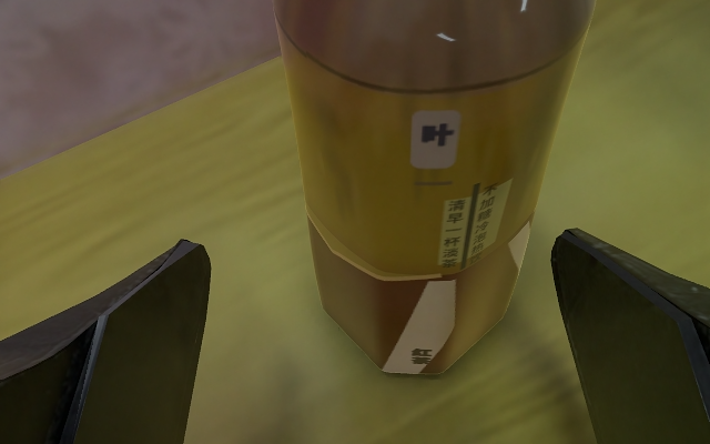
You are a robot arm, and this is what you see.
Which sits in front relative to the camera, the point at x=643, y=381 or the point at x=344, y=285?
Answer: The point at x=643, y=381.
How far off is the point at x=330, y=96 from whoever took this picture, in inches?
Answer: 4.6 inches.
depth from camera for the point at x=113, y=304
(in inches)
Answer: 4.2 inches.
